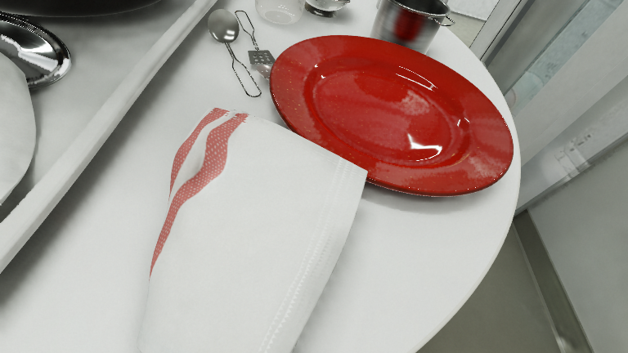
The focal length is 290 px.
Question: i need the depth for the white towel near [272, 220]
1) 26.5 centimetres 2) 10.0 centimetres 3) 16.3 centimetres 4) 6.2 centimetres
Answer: 3

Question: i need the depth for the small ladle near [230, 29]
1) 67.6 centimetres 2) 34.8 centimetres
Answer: 2

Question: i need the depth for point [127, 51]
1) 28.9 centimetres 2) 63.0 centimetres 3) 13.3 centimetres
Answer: 1

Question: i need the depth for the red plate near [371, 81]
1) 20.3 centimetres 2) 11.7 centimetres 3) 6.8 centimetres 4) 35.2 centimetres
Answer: 4

